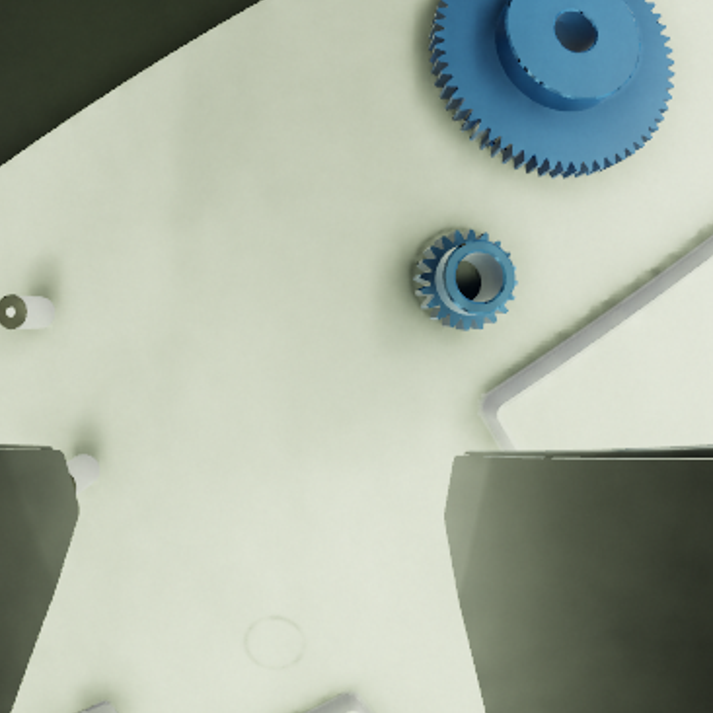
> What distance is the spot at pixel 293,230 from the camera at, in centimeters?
16.5 centimeters
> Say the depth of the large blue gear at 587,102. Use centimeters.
14.9 centimeters
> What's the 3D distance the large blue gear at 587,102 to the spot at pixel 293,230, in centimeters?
7.4 centimeters
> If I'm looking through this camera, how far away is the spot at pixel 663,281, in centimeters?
16.5 centimeters
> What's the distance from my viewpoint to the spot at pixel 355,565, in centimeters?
17.0 centimeters
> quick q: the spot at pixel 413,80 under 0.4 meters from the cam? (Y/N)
Y
